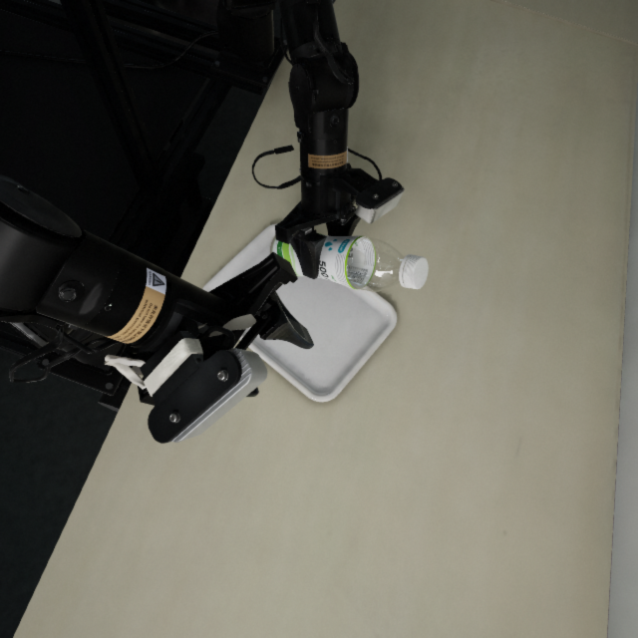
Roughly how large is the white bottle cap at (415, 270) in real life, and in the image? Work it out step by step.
Physical size ≈ 3.9 cm
Endpoints: (412, 289), (418, 256)
Size in pixels = √((418 - 412)² + (289 - 256)²) = 34 px
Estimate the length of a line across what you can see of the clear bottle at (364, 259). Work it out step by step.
Physical size ≈ 6.7 cm
Endpoints: (360, 288), (369, 236)
Size in pixels = √((369 - 360)² + (288 - 236)²) = 53 px
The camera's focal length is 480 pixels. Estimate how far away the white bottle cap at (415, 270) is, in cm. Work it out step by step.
Distance from the camera = focal length · physical size / size in pixels = 480 · 3.9 / 34 = 55.1 cm
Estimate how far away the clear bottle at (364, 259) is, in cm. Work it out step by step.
Distance from the camera = focal length · physical size / size in pixels = 480 · 6.7 / 53 = 60.7 cm
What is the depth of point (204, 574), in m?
0.61
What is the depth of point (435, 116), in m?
0.92
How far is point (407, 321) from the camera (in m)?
0.76
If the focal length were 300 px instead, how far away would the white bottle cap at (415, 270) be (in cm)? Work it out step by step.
Distance from the camera = focal length · physical size / size in pixels = 300 · 3.9 / 34 = 34.4 cm
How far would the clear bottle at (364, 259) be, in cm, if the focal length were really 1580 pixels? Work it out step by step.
Distance from the camera = focal length · physical size / size in pixels = 1580 · 6.7 / 53 = 199.7 cm
